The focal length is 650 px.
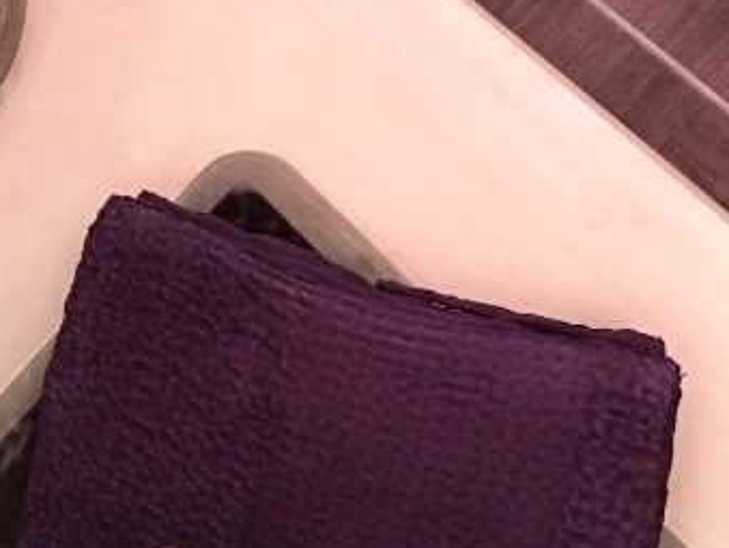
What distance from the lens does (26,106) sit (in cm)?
13.7

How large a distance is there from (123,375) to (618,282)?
0.089 m

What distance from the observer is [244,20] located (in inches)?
5.12

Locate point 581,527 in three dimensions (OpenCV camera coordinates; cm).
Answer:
(3.0, 3.6, 9.9)

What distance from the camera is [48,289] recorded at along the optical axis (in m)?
0.137

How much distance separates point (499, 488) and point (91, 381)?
7.0 centimetres

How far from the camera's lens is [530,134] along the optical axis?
12.3 cm

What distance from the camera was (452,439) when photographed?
103 millimetres

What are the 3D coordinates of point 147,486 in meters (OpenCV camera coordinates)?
(-0.037, 0.036, 0.109)

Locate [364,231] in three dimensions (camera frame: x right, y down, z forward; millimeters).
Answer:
(-1, -9, 128)

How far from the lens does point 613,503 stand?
0.324 ft

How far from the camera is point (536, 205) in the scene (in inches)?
4.85

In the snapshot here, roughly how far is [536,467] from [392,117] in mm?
67

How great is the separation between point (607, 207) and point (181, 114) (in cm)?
8.5

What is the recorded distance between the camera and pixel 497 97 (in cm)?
12.4

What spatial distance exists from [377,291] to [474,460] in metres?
0.032

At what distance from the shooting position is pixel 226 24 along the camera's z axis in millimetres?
131
